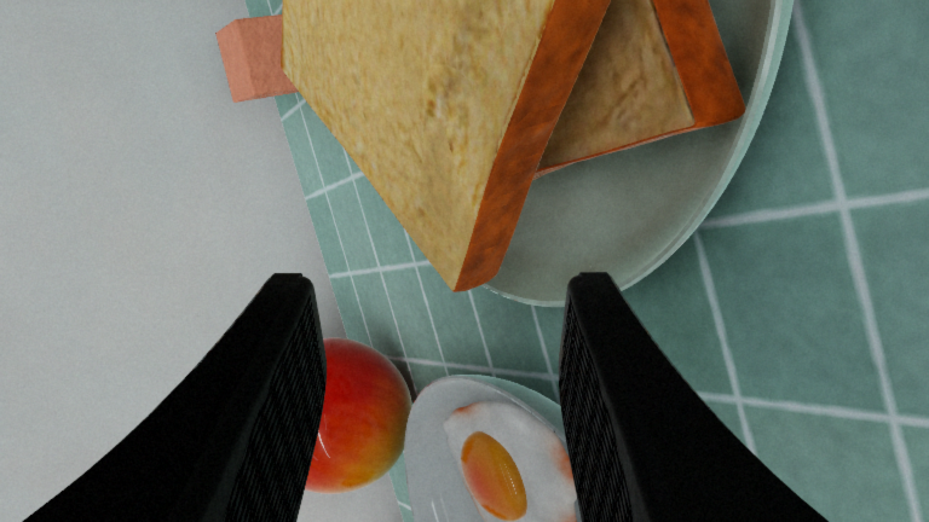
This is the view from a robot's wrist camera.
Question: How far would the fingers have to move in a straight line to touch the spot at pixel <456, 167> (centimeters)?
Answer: The gap from the gripper tips to the spot at pixel <456, 167> is around 6.6 cm.

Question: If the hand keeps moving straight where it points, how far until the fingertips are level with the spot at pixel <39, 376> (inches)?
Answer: Along the tool axis, the spot at pixel <39, 376> sits beyond the tool tip by 5.9 in.

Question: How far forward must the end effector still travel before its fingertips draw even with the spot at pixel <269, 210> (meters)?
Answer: Projected onto the approach axis, the distance from the fingertips to the spot at pixel <269, 210> comes to 0.253 m.

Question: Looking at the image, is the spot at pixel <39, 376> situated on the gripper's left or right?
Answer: Compared with the jaws, the spot at pixel <39, 376> is off to the left.

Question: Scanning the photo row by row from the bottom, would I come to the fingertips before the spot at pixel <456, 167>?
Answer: Yes.

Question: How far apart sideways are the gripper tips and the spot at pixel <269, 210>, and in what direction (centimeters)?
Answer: For the fingers to line up with the spot at pixel <269, 210>, the hand should shift 10.9 cm to the left.

